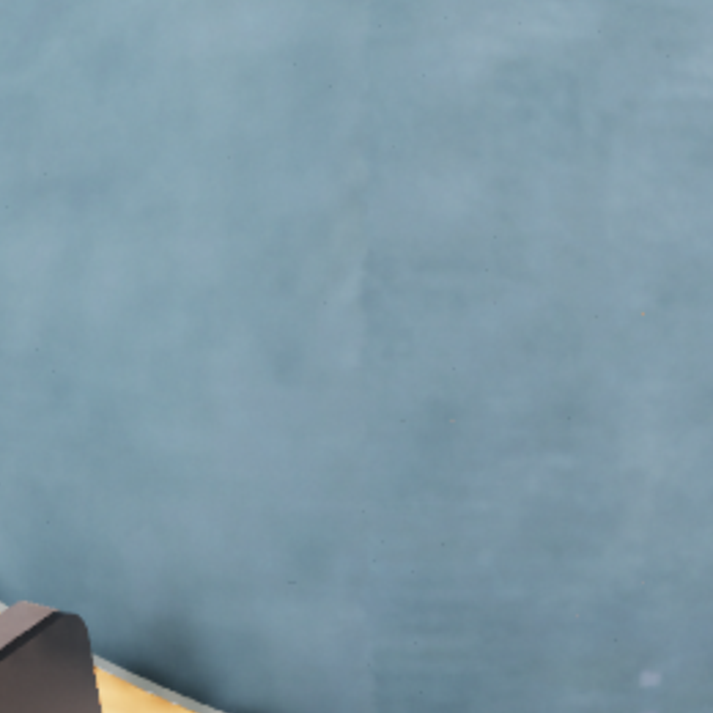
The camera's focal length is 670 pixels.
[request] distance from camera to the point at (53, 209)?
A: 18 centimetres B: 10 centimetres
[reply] B
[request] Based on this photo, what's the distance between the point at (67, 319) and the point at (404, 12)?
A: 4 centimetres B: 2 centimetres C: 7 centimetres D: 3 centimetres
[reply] C
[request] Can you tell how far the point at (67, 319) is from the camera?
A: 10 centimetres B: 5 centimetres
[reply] A
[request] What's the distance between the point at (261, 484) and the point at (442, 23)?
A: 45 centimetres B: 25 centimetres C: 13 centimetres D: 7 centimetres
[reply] D
